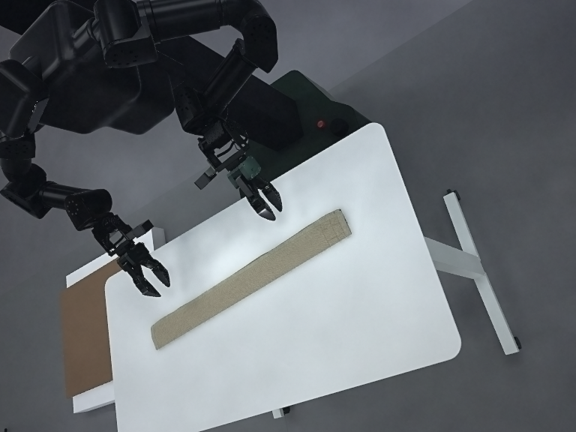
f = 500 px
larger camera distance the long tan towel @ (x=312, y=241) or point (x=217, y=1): the long tan towel @ (x=312, y=241)
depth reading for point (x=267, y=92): 6.1 feet
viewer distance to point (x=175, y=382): 5.0 feet
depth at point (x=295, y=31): 8.4 feet
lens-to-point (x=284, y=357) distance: 4.2 feet
